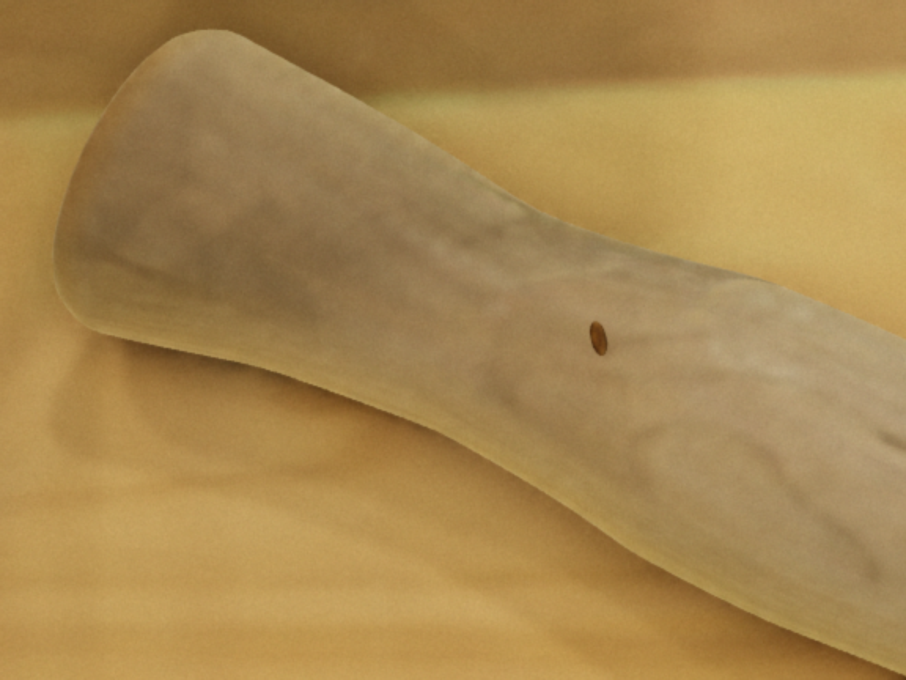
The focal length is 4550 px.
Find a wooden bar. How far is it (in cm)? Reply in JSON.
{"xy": [450, 321], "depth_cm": 56.6}
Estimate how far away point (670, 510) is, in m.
0.558
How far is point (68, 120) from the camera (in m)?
0.619
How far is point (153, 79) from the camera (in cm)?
57.4
